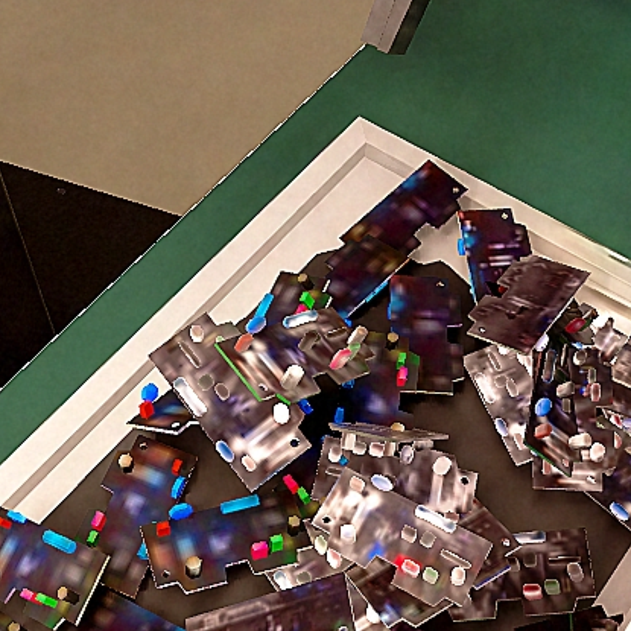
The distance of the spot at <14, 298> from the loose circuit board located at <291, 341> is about 45.1 cm.
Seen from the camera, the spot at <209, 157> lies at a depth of 171.3 cm.
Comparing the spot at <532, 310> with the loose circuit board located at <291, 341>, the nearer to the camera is the loose circuit board located at <291, 341>.
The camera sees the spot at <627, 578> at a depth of 52.1 cm.
